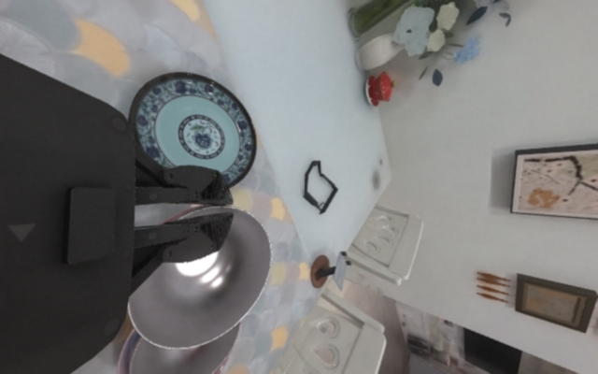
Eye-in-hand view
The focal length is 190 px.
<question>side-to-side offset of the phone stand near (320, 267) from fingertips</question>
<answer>Right by 9.4 centimetres</answer>
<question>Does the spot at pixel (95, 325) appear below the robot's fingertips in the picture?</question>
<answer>Yes</answer>
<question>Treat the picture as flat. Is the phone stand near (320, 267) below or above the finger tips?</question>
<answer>Below</answer>
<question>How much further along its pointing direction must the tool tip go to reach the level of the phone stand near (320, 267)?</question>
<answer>Around 37.4 centimetres</answer>
